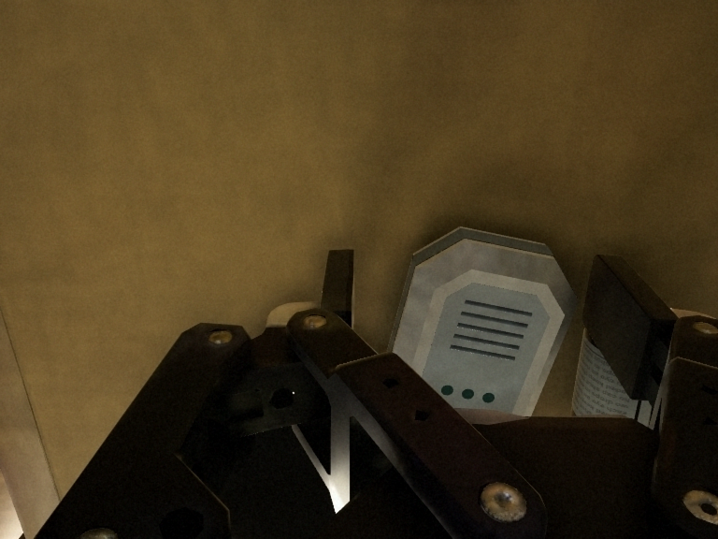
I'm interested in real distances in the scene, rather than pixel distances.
Give an estimate of the distance between pixel (500, 213) and pixel (659, 58). -> Approx. 2.1 inches.
From this vantage point, how far off is pixel (659, 58)? -> Approx. 5.9 inches.
Tell me the distance between pixel (112, 369) and pixel (94, 466). -> Approx. 4.7 inches.
Guess how far pixel (500, 213) is from the lens. -> Approx. 6.6 inches.
